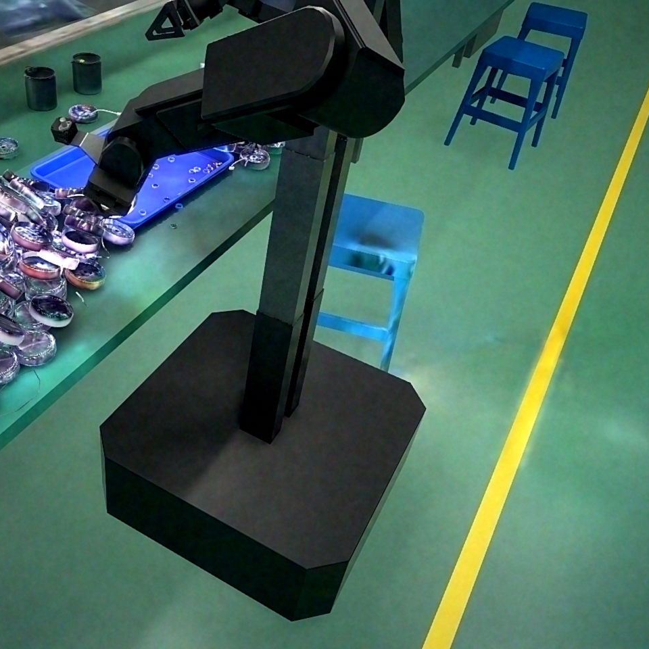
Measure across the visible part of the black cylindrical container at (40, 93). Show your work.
Physical size ~ 9.9 cm
Opposite edges: (39, 67), (42, 111)
Size in the image = sqrt((42 - 39)**2 + (111 - 67)**2) = 44 px
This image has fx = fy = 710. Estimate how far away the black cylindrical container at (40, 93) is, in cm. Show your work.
Depth = focal length * physical size / size in the image = 710 * 9.9 / 44 = 159.8 cm
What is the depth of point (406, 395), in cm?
173.0
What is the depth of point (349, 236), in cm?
191.2
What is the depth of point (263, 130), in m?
0.722
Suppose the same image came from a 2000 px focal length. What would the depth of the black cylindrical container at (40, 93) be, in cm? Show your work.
Depth = focal length * physical size / size in the image = 2000 * 9.9 / 44 = 450.0 cm
